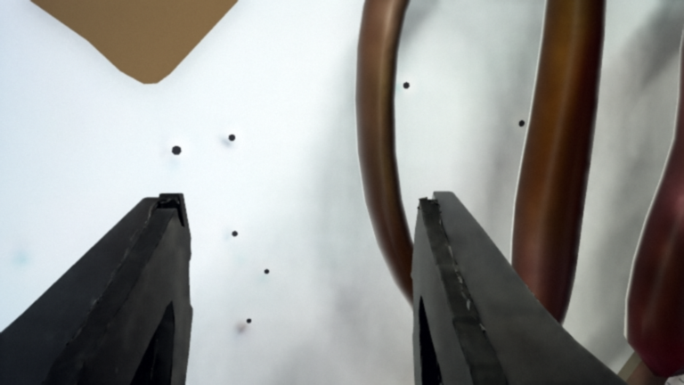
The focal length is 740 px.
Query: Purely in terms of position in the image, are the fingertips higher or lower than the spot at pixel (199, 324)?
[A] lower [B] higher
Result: B
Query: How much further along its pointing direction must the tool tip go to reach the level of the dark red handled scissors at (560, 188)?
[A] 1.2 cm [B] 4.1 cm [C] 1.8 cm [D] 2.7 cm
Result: B
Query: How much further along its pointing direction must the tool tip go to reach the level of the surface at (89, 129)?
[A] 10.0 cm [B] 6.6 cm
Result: B
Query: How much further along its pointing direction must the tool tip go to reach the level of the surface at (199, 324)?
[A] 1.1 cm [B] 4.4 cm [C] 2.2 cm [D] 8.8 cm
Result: B
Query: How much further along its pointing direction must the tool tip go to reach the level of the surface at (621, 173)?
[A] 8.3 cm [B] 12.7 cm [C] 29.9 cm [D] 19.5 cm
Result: A
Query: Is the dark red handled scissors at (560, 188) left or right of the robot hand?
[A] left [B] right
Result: B
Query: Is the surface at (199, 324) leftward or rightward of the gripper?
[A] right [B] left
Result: B
